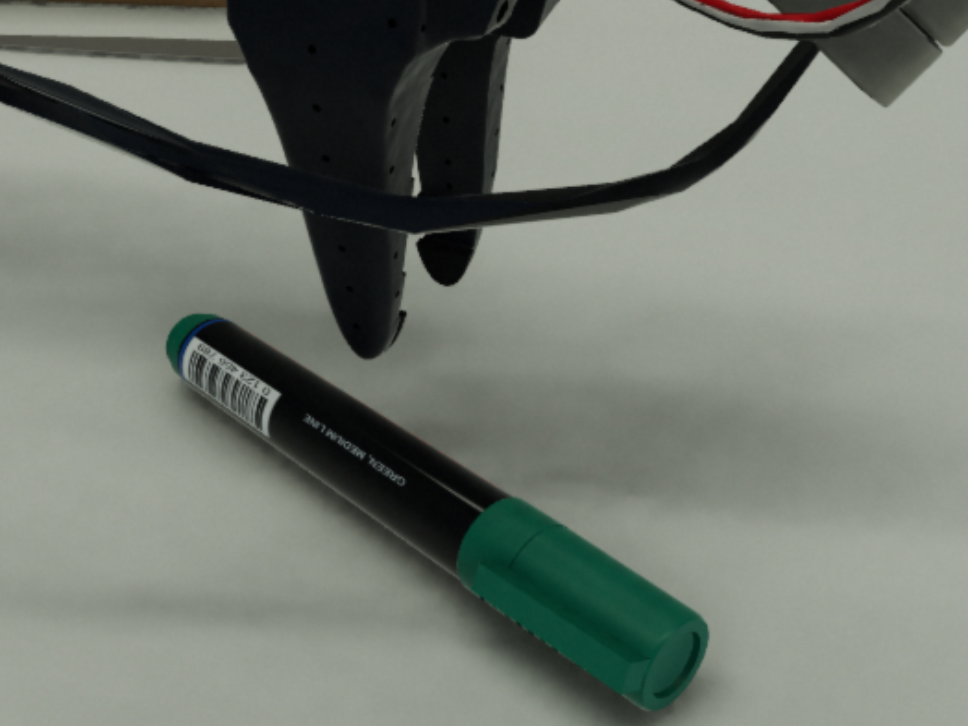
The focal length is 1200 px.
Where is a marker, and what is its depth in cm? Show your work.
Location: (414, 496)
Edges: (306, 469), (352, 395)
Apparent size = sqrt((352 - 306)^2 + (469 - 395)^2) = 87 px
True size ≈ 1.6 cm
Distance from the camera = focal length * true size / apparent size = 1200 * 1.6 / 87 = 22.1 cm
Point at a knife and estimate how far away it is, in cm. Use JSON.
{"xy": [178, 48], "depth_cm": 48.1}
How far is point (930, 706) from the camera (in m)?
0.191
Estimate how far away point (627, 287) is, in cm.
31.9
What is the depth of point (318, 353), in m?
0.278
